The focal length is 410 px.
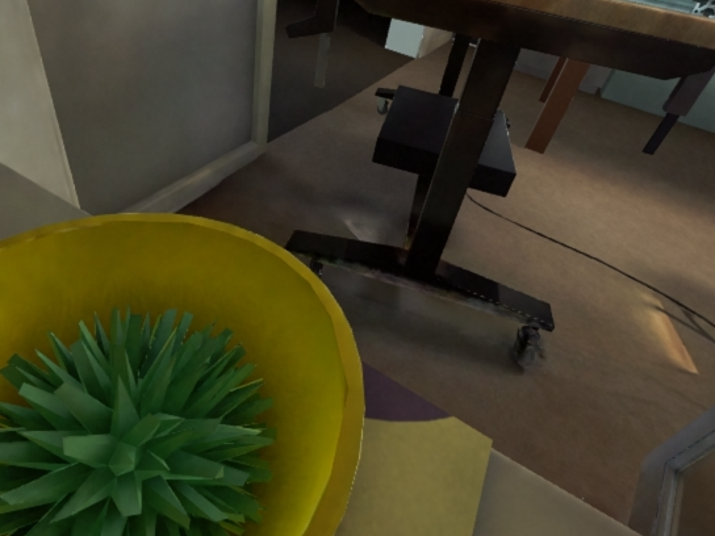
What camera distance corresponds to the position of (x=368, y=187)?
135.9 cm

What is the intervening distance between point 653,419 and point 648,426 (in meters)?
0.03

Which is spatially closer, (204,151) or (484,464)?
(484,464)

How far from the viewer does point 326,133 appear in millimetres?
1582

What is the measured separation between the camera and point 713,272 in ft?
4.79

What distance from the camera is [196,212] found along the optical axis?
1.09 meters

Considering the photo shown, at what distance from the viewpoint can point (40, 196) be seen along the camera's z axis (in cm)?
11.6

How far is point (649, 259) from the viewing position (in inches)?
56.27

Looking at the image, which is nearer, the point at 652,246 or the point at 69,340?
the point at 69,340

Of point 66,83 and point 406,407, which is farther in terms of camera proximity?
point 66,83

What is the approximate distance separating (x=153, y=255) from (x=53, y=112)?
0.12 meters

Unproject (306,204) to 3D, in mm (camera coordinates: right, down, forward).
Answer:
(-163, -223, 1218)

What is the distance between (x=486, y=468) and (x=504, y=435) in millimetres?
851

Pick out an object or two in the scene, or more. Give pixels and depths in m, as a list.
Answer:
- green spiky ball [72,467]: 0.048 m

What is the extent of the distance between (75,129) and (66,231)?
2.880 ft

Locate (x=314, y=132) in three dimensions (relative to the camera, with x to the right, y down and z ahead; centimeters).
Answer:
(-18.5, -58.7, 156.7)

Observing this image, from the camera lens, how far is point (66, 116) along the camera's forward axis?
2.279 ft

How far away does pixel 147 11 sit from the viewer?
71.6cm
